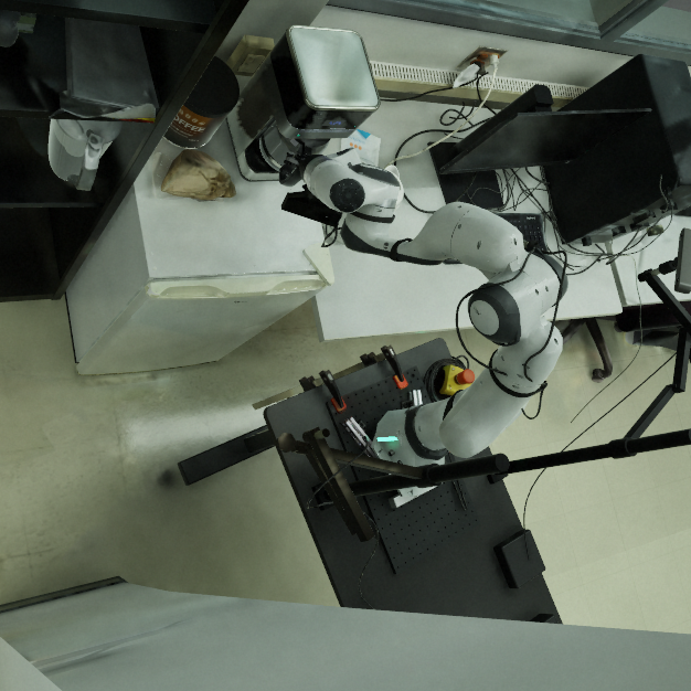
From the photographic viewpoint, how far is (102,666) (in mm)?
1098

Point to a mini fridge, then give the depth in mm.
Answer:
[216,325], 2120 mm

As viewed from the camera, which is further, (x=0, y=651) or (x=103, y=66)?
(x=0, y=651)

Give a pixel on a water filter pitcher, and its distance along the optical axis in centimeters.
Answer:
(72, 158), 172.5 centimeters

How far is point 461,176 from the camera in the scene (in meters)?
2.503

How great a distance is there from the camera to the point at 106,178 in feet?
6.204

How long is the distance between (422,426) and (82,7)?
43.13 inches

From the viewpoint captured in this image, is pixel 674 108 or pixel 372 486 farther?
pixel 674 108

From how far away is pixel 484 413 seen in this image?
1.570 metres

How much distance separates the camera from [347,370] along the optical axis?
2.193m

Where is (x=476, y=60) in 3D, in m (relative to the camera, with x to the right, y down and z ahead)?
(0.401, -0.875, 2.373)

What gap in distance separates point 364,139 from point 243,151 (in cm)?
54.6

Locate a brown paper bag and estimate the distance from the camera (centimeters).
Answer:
[205,184], 181.9 centimeters

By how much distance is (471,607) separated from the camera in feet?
6.554

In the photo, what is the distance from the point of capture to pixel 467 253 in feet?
4.703

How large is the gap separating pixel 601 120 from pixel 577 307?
682 millimetres

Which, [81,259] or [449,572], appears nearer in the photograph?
[449,572]

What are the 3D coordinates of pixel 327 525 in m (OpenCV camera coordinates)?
(-0.043, 0.432, 1.848)

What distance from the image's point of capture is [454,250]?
1454 millimetres

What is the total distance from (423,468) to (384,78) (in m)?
1.267

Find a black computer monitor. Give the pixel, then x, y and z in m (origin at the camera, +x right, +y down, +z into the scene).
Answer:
(480,151), at (0.374, -0.535, 2.137)
